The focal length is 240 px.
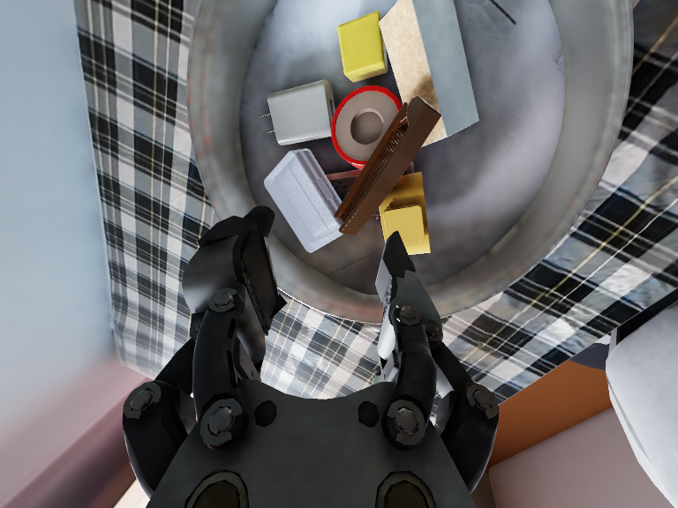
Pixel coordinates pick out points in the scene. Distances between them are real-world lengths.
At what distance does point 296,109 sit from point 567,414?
1755 mm

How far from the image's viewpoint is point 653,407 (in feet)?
0.667

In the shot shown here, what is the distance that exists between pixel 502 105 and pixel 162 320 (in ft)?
1.681

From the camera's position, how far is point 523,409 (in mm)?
1243

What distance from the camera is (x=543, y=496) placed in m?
1.151

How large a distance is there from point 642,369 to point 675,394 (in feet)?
0.114

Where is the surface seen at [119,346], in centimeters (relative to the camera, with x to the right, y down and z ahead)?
(-42.8, 18.0, 47.8)

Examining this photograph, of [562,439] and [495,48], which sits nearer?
[495,48]

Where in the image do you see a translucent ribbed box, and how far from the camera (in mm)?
(294,181), 203 mm

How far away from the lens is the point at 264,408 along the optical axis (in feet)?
0.204

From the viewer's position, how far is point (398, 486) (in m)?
0.053

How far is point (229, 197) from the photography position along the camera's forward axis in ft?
0.715

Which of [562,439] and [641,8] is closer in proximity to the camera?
[641,8]

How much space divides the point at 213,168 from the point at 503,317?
30.3 centimetres

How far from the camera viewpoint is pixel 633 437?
0.252m

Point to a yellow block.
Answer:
[358, 62]

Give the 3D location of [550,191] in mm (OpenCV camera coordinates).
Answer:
(146, -43, 170)

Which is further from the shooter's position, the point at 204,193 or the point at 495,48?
the point at 204,193

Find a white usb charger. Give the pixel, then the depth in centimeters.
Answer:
[295, 115], 19.0 centimeters

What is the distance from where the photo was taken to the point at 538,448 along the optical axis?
127.3 cm

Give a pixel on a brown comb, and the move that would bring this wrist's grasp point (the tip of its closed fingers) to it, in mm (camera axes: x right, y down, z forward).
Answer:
(400, 152), offset (40, -52, 10)
